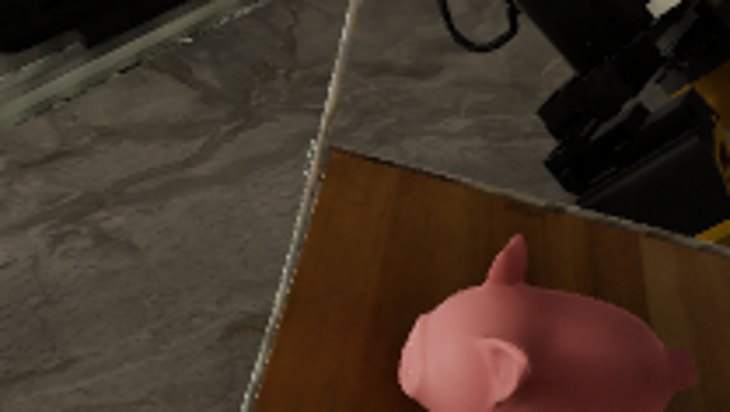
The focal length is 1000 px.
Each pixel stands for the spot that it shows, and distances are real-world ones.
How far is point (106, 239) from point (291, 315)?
257mm

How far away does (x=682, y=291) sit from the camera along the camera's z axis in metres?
0.246

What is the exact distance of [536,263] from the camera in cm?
24.1

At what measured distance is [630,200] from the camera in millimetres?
406

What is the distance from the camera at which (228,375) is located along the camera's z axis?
404mm

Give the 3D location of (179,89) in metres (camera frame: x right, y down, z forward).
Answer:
(-0.104, -0.065, 0.550)

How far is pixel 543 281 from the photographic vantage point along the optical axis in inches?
9.33

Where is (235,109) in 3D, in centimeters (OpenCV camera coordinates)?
(-7.2, -5.3, 54.6)

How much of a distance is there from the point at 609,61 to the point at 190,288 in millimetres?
198

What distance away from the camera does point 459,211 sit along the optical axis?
0.250 metres

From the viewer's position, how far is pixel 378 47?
0.633 m

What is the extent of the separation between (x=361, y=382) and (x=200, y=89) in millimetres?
379

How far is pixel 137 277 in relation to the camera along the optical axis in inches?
17.04

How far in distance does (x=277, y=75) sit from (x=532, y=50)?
186 mm
